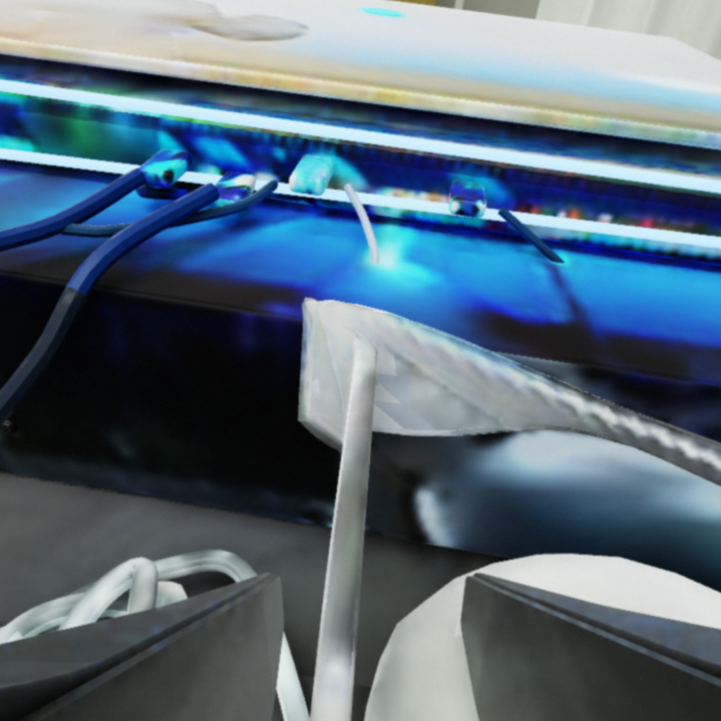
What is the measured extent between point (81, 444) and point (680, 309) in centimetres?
21.2

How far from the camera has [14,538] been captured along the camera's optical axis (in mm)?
203

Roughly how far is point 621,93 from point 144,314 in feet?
0.650

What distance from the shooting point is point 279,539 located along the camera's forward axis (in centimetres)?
21.5

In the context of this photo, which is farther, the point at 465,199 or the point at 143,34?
the point at 143,34

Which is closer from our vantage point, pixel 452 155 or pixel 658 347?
pixel 658 347

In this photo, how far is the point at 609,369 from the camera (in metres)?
0.162

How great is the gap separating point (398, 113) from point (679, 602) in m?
0.201

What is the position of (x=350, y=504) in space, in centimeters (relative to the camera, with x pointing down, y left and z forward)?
(2.3, 0.2, 9.0)

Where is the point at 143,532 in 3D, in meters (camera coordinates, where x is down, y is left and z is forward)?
(0.063, 0.079, 0.211)

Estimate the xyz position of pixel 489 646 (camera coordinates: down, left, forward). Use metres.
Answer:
(0.038, -0.017, 0.076)

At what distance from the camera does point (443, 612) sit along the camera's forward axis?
115 millimetres

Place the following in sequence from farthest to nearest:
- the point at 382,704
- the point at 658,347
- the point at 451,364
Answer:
the point at 658,347 > the point at 451,364 > the point at 382,704

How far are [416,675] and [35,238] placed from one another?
0.150 meters

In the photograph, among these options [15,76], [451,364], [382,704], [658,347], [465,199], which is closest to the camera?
[382,704]

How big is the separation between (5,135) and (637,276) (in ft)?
0.783

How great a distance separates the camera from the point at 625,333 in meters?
0.177

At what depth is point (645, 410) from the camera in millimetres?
169

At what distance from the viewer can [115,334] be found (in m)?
0.175

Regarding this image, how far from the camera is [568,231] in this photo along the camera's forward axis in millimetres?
215

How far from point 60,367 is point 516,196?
0.544 feet

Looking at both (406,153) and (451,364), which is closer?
(451,364)

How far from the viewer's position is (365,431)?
105 mm
